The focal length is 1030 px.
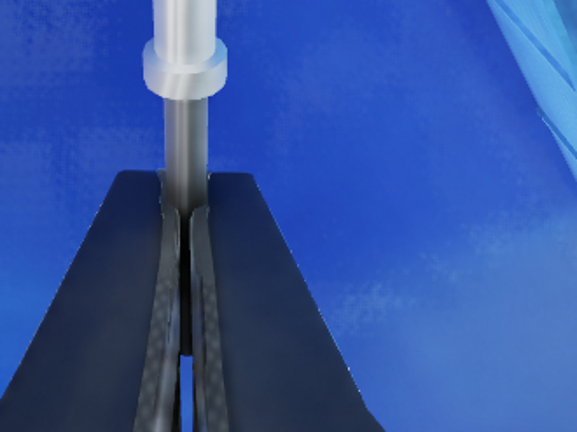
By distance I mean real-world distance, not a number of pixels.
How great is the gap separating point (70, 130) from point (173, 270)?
4.66 inches

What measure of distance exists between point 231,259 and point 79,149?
120mm

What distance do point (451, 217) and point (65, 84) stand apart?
97 mm

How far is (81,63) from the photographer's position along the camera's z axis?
174mm

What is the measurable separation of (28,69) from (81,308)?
0.375 feet

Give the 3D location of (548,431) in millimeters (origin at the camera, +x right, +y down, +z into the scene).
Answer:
(77, 64, 319)

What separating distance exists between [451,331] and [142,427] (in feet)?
0.71

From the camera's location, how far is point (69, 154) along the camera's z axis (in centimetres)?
18.7

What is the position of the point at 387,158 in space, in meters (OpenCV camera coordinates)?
(0.020, -0.012, 0.213)

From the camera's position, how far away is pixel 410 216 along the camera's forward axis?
0.23 metres

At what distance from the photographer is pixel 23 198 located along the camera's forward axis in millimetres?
191

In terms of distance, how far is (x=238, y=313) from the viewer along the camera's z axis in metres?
0.07

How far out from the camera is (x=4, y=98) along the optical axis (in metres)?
0.17

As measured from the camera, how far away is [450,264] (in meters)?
0.25

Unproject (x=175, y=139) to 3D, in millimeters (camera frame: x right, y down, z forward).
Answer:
(-8, -6, 75)

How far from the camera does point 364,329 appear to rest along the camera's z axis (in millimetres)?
254

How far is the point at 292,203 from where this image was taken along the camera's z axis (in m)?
0.21
